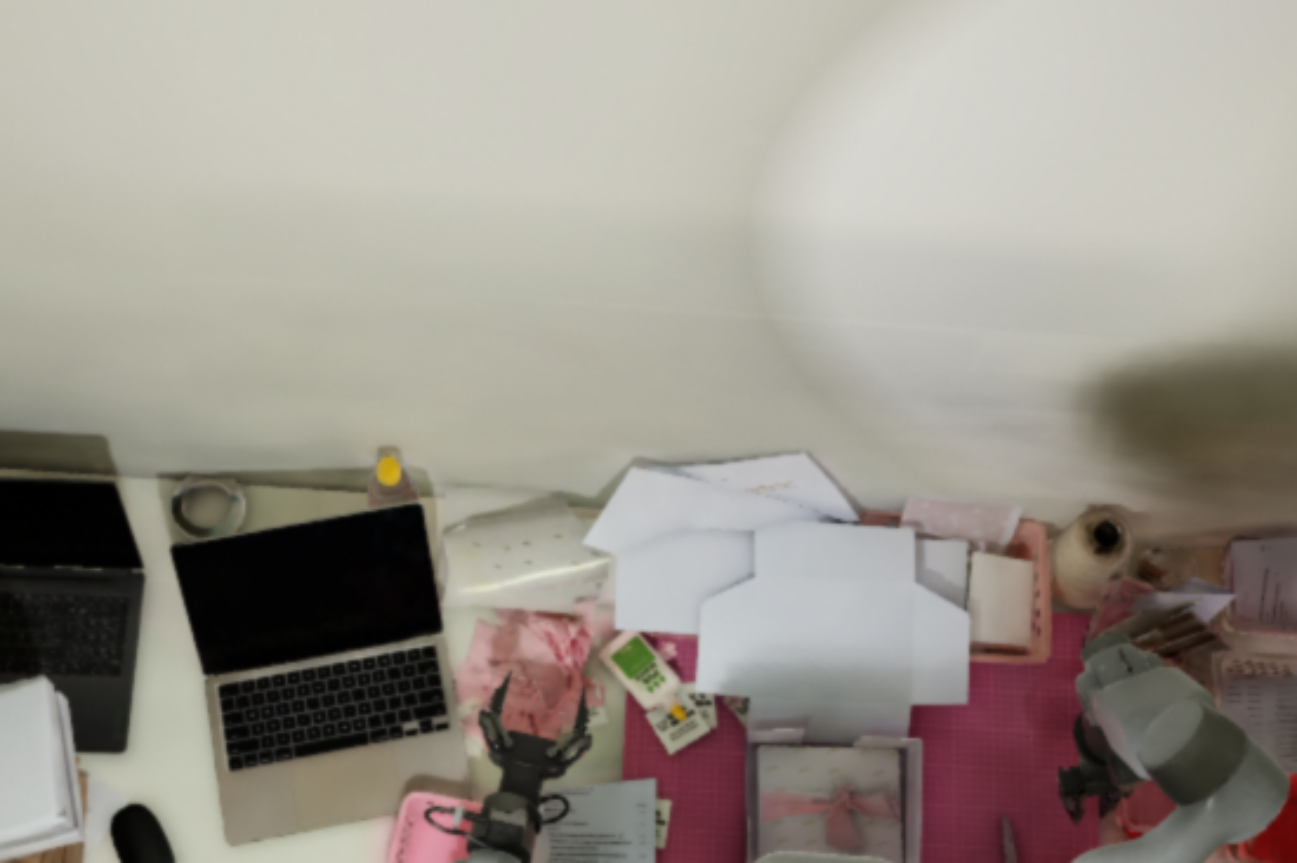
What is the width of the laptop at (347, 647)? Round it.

The real width of the laptop at (347, 647) is about 31 cm.

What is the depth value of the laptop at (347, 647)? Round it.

From the viewpoint of this photo, the laptop at (347, 647) is 255 cm away.

